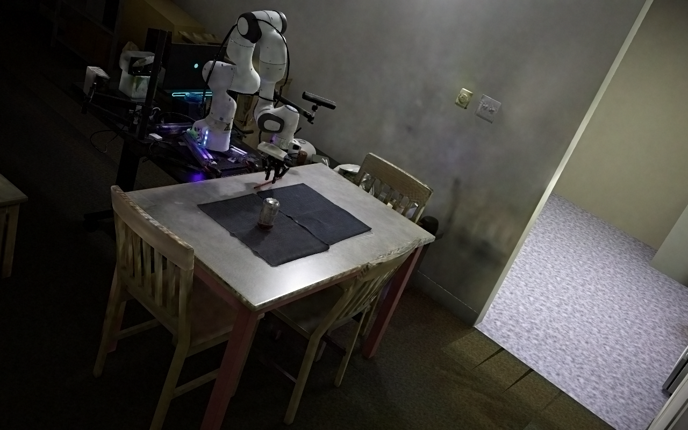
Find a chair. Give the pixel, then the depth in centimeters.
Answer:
(329, 305), 272.4 centimeters

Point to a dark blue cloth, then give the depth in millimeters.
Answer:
(339, 226), 2723 millimeters

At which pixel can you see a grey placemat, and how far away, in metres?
(286, 250), 2.399 metres

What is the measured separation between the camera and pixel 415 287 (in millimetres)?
4054

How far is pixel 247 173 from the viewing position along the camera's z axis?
2.89m

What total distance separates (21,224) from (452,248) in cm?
241.1

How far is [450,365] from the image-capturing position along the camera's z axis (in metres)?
3.43

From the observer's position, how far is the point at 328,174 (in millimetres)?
3202

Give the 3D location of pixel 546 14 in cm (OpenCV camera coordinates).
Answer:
(106.0, -105.2, 330.4)

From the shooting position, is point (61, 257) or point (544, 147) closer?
point (61, 257)

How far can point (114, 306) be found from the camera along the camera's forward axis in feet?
7.90

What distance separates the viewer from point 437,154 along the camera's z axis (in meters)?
3.83

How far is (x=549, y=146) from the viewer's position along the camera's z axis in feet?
11.15

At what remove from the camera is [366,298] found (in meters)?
2.55

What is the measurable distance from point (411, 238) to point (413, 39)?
1.51 m

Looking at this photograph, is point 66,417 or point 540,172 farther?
point 540,172

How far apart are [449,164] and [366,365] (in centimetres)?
132.7

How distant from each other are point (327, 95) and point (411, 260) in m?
1.71

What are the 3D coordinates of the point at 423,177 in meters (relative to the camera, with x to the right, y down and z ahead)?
(0.492, -0.232, 3.912)

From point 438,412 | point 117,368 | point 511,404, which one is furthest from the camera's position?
point 511,404
